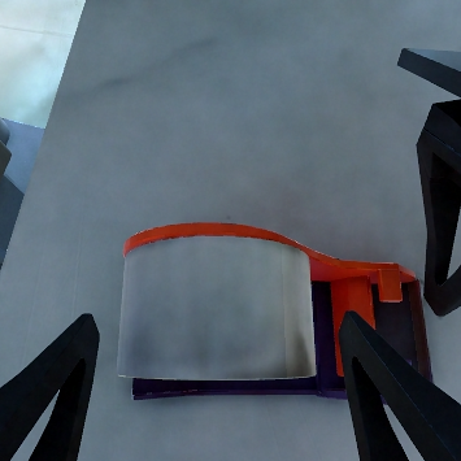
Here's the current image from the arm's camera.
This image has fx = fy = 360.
Length of the white tape roll at (205, 336)? In meters, please. Roughly is fine. Estimated 0.08 meters.
Tell me the width of the white tape roll at (205, 336) in the real world. In meters, please. Roughly is fine. About 0.05 meters across.
